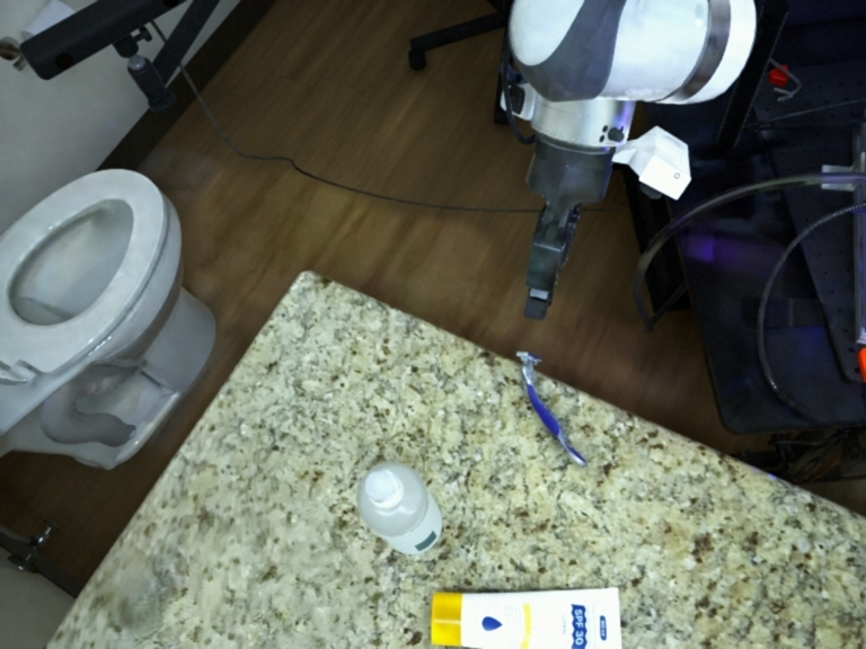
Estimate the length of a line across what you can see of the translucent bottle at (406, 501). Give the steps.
Physical size ≈ 5.3 cm
Endpoints: (376, 532), (425, 484)
Size in pixels = √((425 − 376)² + (532 − 484)²) = 69 px
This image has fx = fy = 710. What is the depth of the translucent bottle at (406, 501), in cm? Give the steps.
Distance = focal length × physical size / size in pixels = 710 × 5.3 / 69 = 54.5 cm
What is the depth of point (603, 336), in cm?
162.0
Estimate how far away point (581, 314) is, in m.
1.650
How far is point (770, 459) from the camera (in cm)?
135.4
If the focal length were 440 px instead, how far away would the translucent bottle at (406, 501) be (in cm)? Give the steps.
Distance = focal length × physical size / size in pixels = 440 × 5.3 / 69 = 33.8 cm
